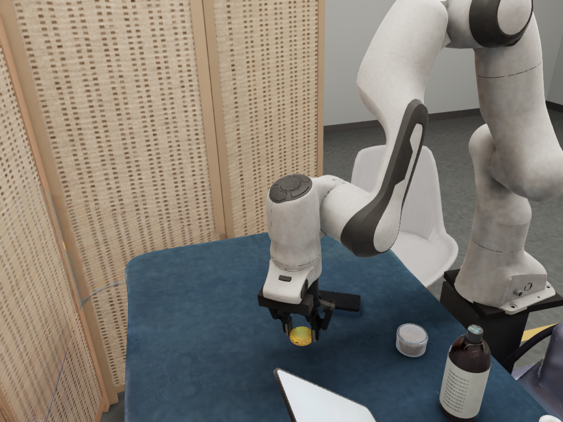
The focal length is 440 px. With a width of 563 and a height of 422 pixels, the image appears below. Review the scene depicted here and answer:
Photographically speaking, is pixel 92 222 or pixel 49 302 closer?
pixel 49 302

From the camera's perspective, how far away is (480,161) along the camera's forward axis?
942mm

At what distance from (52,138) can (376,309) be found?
0.977m

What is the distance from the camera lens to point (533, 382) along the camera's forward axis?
101.0cm

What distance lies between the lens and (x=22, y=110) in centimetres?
114.3

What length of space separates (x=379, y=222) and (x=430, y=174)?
124.5cm

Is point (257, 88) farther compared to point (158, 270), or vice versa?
point (257, 88)

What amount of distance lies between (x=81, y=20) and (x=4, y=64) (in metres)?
0.217

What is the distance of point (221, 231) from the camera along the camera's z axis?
1.526 metres

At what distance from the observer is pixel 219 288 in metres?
1.113

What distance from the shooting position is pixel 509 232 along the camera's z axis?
927mm

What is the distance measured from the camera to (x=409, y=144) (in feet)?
2.214

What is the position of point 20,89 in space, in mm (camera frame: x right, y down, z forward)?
(-672, -312, 1138)

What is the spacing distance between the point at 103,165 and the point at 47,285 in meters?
0.372

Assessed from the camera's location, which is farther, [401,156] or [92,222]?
[92,222]

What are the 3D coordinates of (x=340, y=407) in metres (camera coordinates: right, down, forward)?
(0.090, 0.303, 0.680)

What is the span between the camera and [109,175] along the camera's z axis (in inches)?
51.92
